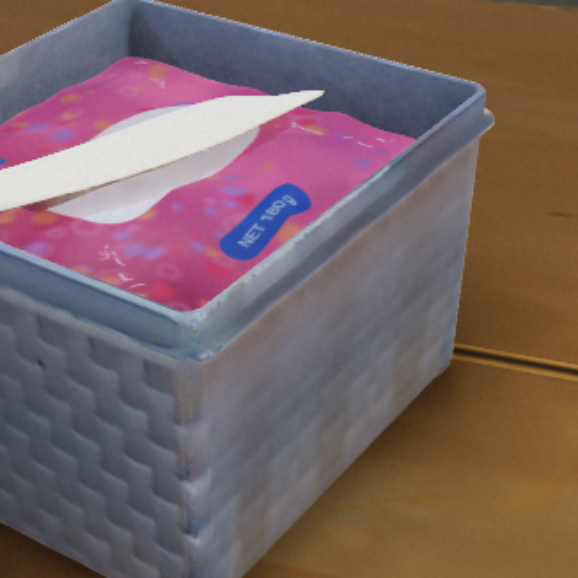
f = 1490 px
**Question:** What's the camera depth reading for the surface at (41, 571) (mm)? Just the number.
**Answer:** 360

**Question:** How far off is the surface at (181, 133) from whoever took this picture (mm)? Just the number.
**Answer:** 364

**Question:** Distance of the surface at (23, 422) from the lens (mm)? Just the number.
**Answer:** 344

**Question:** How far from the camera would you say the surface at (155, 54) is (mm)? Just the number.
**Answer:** 443

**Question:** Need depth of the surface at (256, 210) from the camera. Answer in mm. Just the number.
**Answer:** 361

